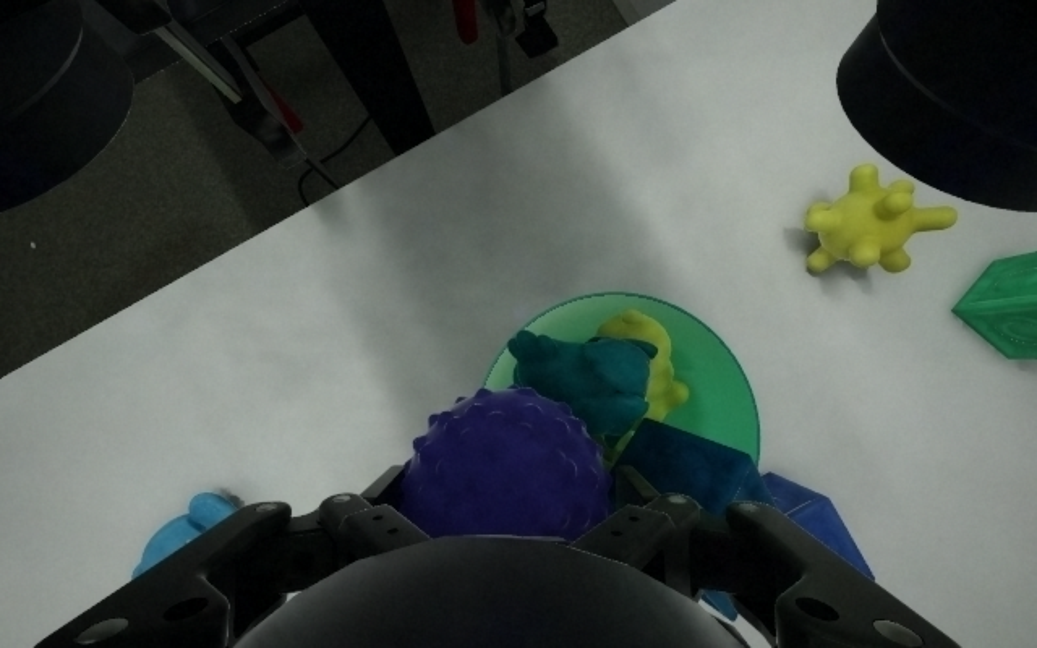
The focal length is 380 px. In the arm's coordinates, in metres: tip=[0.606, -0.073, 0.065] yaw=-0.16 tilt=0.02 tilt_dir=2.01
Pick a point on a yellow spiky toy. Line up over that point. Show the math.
Yellow spiky toy: at (857, 221)
Going straight down, the gripper lands at: (513, 459)
Offset right in the image ≈ 0.221 m
Offset up in the image ≈ 0.142 m
Image right, in the arm's axes = (cos(yaw), sin(yaw)) = (cos(-0.16), sin(-0.16)) = (0.987, -0.159)
Image up, in the arm's axes = (-sin(yaw), cos(yaw)) = (0.159, 0.987)
Move = offset right × image right + offset up × image up = 0.221 × (0.987, -0.159) + 0.142 × (0.159, 0.987) = (0.241, 0.105) m
New position = tip + move = (0.606, -0.073) + (0.241, 0.105) = (0.847, 0.032) m
Length of the move = √(0.241² + 0.105²) = 0.263 m
Lined up already (within 0.02 m)? 0.263 ≥ 0.02, so no
